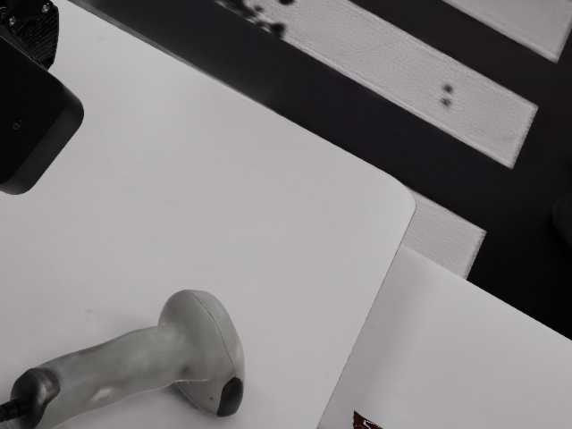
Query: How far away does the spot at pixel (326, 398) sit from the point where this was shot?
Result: From where the picture was taken, the spot at pixel (326, 398) is about 0.939 metres away.
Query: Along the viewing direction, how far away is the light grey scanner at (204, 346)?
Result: The camera sees the light grey scanner at (204, 346) at a depth of 0.820 metres.
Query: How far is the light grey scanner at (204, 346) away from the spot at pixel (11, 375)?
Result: The light grey scanner at (204, 346) and the spot at pixel (11, 375) sit about 0.124 metres from each other.
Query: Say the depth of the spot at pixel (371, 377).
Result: In camera coordinates, the spot at pixel (371, 377) has a depth of 1.051 metres.
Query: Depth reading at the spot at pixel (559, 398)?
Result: The spot at pixel (559, 398) lies at roughly 1.134 metres from the camera.
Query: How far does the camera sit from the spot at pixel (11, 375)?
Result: The z-distance from the camera to the spot at pixel (11, 375) is 0.832 metres.
